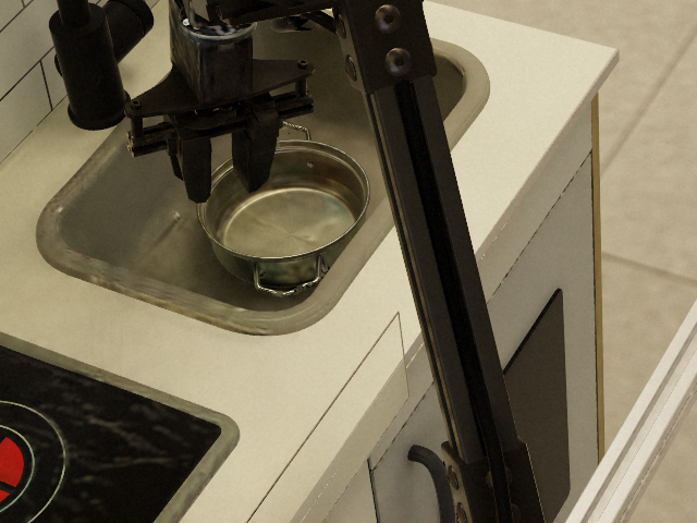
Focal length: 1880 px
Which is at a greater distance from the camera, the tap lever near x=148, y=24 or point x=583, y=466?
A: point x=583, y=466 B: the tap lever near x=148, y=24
A
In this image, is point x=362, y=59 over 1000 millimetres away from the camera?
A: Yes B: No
B
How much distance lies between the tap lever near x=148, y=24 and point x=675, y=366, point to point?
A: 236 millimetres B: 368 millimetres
B
